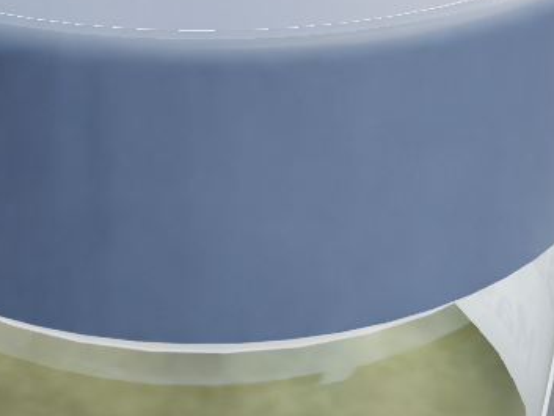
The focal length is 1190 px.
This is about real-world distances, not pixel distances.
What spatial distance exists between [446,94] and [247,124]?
0.052 feet

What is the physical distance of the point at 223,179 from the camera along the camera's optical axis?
0.090 m

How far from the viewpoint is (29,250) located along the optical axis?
0.311 ft

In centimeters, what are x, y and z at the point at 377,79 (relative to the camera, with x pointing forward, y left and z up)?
(8.8, -0.7, 0.9)

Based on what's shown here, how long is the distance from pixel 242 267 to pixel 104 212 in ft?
0.039

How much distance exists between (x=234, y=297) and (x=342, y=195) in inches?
0.48

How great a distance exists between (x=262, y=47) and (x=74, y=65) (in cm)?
1.4

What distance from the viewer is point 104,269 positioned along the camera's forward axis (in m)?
0.094

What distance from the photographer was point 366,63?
0.087 meters

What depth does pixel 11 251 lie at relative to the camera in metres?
0.096

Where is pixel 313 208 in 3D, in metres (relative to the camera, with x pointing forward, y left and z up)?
(0.092, -0.003, 0.000)

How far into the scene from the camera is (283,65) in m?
0.085

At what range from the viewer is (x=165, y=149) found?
0.088 m

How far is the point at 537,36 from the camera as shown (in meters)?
0.094

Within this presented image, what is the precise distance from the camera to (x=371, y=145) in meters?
0.091

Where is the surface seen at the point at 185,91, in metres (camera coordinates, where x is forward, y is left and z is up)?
(0.085, 0.007, 0.008)

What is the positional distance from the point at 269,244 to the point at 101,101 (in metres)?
0.018

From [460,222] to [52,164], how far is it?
34mm
